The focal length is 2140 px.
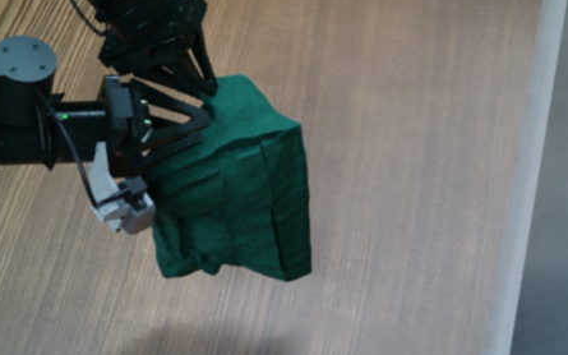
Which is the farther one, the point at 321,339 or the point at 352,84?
the point at 352,84

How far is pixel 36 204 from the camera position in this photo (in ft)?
7.588

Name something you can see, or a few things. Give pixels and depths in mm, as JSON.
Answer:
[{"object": "green cloth", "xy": [243, 211], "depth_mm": 2067}]

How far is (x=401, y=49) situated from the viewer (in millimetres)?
2486

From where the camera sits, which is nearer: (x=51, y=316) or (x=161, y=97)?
(x=161, y=97)

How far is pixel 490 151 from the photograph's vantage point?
2393 mm

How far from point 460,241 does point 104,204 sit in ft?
1.796

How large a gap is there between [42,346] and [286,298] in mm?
260

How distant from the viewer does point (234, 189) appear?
80.27 inches

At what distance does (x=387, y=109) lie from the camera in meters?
2.425

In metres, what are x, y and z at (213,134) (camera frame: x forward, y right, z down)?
(2.013, -0.066, -0.040)

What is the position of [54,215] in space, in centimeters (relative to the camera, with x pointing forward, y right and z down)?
(230.5, -24.8, 4.1)

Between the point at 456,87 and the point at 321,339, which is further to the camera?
the point at 456,87

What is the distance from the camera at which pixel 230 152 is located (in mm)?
2022

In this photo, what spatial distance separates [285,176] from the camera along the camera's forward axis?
2.055 meters

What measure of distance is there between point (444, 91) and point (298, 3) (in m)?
0.214

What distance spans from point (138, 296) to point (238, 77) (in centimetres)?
31.4

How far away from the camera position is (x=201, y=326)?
222.2cm
